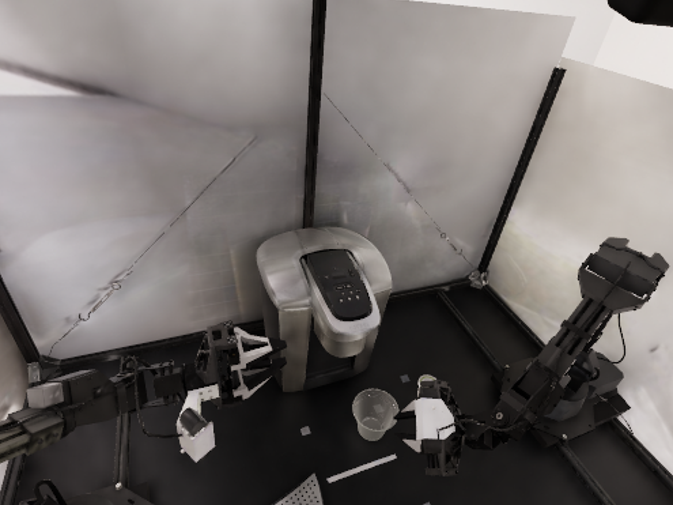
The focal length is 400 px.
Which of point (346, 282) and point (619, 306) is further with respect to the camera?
point (346, 282)

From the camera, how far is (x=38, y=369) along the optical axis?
34.81 inches

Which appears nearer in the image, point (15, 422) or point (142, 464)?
point (15, 422)

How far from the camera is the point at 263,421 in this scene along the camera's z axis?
865mm

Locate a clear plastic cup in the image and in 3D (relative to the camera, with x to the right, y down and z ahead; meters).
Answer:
[380, 406], at (0.101, 0.332, 0.869)

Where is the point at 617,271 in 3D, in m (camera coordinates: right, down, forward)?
(0.449, 0.030, 0.615)

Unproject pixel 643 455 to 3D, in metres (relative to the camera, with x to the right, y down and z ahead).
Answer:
(0.663, 0.433, 0.834)

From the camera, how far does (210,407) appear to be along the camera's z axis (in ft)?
2.893

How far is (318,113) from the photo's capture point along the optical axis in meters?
0.775

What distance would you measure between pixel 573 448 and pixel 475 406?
0.216 m

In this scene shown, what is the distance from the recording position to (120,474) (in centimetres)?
75.0

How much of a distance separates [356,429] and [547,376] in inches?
16.73

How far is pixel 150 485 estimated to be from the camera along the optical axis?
0.752 m

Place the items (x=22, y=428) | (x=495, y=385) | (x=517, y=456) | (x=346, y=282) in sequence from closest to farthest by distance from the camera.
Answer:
(x=22, y=428), (x=346, y=282), (x=517, y=456), (x=495, y=385)

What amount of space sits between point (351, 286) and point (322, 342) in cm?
12.5

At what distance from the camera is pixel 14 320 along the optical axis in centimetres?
81.3

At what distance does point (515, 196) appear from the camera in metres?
1.089

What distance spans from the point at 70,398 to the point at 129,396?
0.078 m
